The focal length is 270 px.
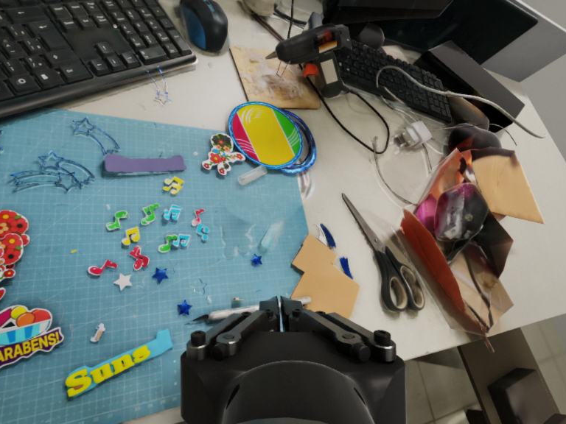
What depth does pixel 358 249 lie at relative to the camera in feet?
1.32

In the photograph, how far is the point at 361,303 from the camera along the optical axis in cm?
37.0

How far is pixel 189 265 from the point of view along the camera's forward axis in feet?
0.91

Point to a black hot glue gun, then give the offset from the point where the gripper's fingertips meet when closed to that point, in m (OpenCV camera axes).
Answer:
[323,40], offset (0.062, -0.328, 0.184)

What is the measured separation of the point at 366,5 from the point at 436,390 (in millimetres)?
1559

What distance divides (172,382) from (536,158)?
1.05 metres

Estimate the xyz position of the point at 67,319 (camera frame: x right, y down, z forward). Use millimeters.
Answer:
(-182, 91, 210)

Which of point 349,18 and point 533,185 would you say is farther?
point 533,185

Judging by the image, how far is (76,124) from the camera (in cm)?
26.3

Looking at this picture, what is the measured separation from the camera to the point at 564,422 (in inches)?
37.44

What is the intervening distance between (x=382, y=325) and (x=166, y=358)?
0.888 feet

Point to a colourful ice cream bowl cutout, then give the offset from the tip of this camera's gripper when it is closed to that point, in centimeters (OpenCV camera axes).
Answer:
(35,334), offset (-19.0, 2.4, -3.7)

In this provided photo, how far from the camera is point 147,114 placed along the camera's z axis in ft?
1.03

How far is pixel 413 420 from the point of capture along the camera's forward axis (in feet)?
4.02

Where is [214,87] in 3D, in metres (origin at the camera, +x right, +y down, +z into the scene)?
(-0.100, -0.177, 0.381)

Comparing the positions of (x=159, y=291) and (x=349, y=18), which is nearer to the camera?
(x=159, y=291)

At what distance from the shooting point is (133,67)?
1.026 ft

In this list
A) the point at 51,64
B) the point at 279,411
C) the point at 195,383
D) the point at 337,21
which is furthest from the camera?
the point at 337,21

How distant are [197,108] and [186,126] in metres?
0.04
